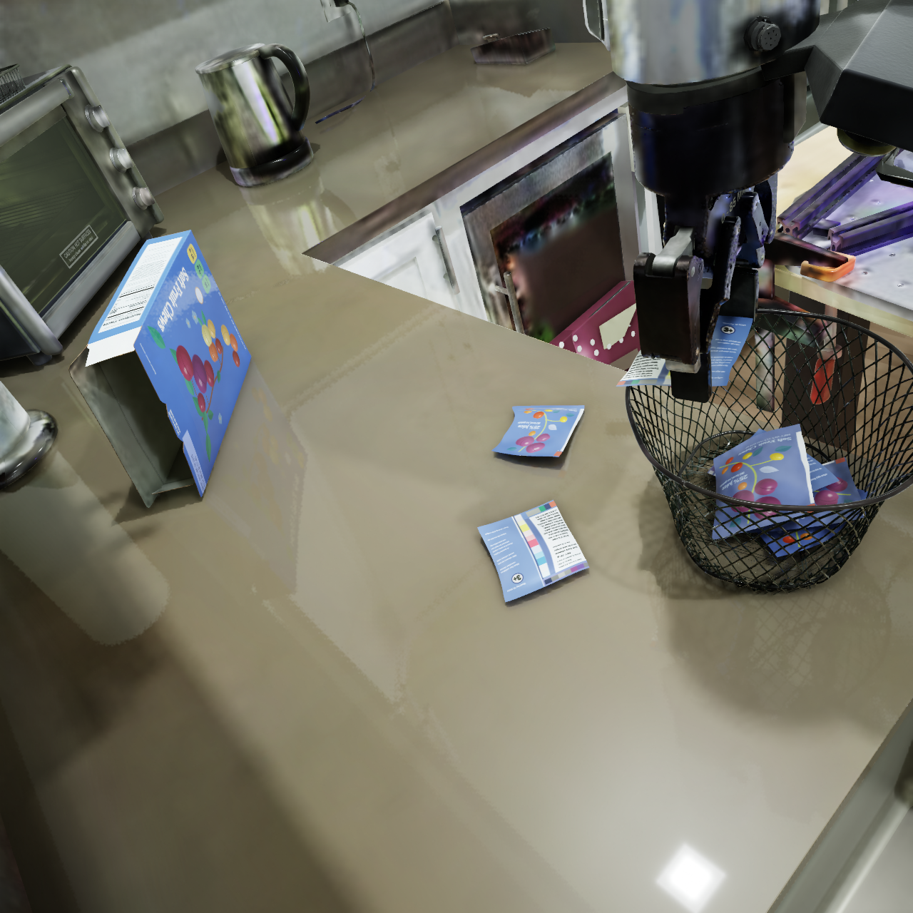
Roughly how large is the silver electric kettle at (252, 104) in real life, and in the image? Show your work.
Physical size ≈ 19.2 cm
Endpoints: (212, 119), (309, 85)
Size in the image = √((309 − 212)² + (119 − 85)²) = 103 px
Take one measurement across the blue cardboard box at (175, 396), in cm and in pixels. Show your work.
Physical size ≈ 20.2 cm
Endpoints: (120, 282), (211, 471)
Size in the image = √((211 − 120)² + (471 − 282)²) = 210 px
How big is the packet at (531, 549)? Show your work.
Physical size ≈ 6.3 cm
Endpoints: (494, 563), (572, 534)
Size in the image = √((572 − 494)² + (563 − 534)²) = 83 px
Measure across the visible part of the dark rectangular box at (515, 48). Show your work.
Physical size ≈ 19.7 cm
Endpoints: (471, 53), (554, 44)
Size in the image = √((554 − 471)² + (53 − 44)²) = 83 px
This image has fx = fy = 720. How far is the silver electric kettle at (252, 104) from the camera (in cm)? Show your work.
Distance from the camera = focal length × physical size / size in the image = 720 × 19.2 / 103 = 134.2 cm
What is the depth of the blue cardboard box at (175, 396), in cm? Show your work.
Distance from the camera = focal length × physical size / size in the image = 720 × 20.2 / 210 = 69.3 cm
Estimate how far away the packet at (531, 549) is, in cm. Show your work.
Distance from the camera = focal length × physical size / size in the image = 720 × 6.3 / 83 = 54.7 cm
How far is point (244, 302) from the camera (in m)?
1.011
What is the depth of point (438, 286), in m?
1.306
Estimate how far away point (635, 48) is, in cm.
30.3
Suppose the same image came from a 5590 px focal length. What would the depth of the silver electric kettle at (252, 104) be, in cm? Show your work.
Distance from the camera = focal length × physical size / size in the image = 5590 × 19.2 / 103 = 1042.0 cm
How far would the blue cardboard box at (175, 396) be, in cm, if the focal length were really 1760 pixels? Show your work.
Distance from the camera = focal length × physical size / size in the image = 1760 × 20.2 / 210 = 169.3 cm
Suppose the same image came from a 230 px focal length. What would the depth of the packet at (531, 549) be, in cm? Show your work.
Distance from the camera = focal length × physical size / size in the image = 230 × 6.3 / 83 = 17.5 cm
